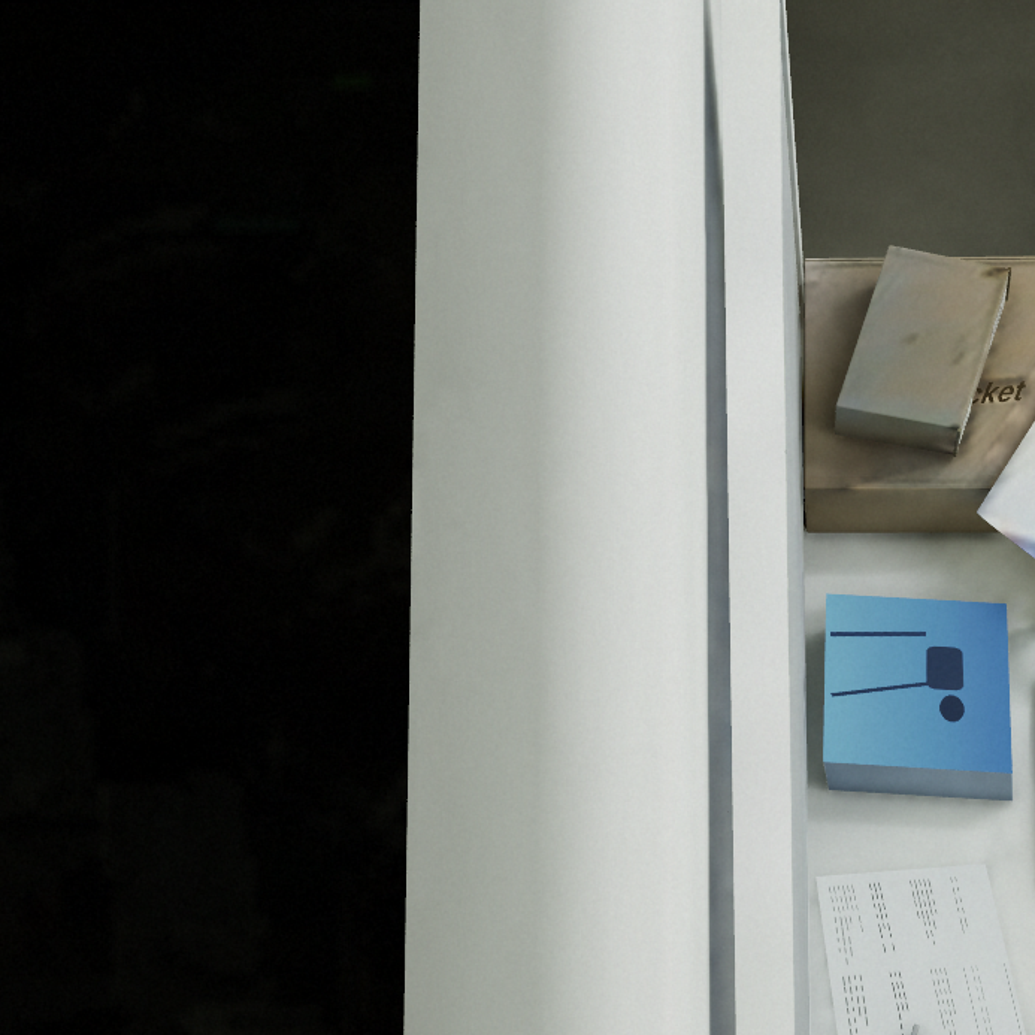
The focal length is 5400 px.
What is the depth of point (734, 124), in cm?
336.4
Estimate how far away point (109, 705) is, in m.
4.655
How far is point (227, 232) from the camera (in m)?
4.811
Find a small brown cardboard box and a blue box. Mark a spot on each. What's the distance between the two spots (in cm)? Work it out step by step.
Small brown cardboard box: pixel (932, 296), depth: about 377.6 cm
Blue box: pixel (889, 660), depth: about 376.9 cm
Difference across the image: about 25.7 cm
Depth difference = 377.6 - 376.9 = 0.7 cm
Straight-line distance = sqrt(difference across the image^2 + depth difference^2) = sqrt(25.7^2 + 0.7^2) = 25.7 cm
